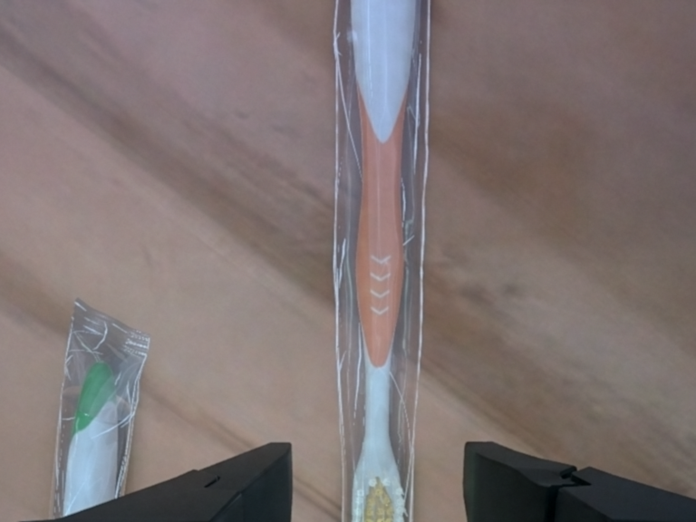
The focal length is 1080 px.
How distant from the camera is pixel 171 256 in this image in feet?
0.858

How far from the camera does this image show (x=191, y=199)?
0.844 ft

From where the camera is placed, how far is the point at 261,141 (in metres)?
0.254

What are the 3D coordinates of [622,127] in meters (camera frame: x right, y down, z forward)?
(0.064, -0.031, 0.255)

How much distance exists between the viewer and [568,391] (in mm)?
276

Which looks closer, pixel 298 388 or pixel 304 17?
pixel 304 17

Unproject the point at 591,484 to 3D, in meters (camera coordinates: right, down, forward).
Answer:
(0.033, 0.031, 0.149)

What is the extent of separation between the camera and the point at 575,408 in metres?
0.277

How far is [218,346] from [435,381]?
55mm

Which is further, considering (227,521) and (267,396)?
(267,396)

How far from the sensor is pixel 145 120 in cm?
25.1

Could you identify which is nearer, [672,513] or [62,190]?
[672,513]

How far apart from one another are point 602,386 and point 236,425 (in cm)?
9.4

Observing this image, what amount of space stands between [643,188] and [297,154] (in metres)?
0.083

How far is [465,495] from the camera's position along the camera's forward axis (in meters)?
0.195

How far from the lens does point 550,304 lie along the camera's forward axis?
26.8 centimetres

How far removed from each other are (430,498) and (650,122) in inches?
4.36

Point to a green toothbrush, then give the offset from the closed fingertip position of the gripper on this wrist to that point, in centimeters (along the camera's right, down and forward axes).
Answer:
(113, 397), offset (-6.2, -0.3, 5.8)
